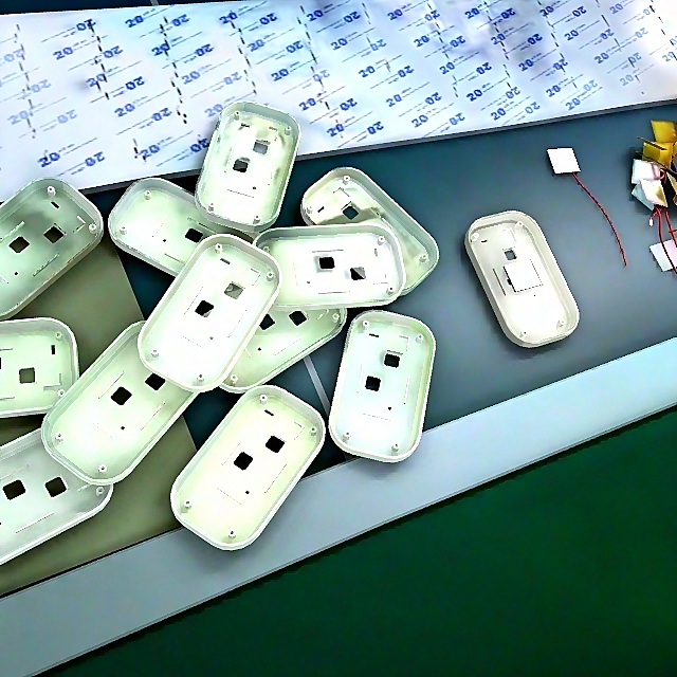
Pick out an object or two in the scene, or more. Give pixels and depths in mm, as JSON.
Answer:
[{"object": "plastic casing", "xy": [290, 249], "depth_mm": 497}]

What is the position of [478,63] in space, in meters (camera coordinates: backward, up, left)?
(-0.591, 0.211, -0.108)

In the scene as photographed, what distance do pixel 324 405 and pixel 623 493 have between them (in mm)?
200

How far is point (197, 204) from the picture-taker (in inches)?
19.26

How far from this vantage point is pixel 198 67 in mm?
543

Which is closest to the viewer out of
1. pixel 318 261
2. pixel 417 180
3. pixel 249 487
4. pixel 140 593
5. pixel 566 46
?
pixel 140 593

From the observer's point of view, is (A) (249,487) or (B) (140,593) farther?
(A) (249,487)

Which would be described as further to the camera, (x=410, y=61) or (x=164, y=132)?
(x=410, y=61)

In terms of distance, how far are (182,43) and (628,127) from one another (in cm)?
34.8

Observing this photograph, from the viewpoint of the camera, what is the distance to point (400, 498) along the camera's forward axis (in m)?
0.455

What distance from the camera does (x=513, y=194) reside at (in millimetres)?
561

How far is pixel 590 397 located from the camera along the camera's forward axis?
0.501m

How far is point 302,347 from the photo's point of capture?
48.5cm

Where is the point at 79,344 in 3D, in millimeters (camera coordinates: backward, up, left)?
(-460, -3, 155)

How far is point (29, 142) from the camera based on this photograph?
1.631ft

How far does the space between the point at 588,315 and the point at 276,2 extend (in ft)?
1.068

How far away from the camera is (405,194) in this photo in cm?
54.4

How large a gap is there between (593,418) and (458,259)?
139 millimetres
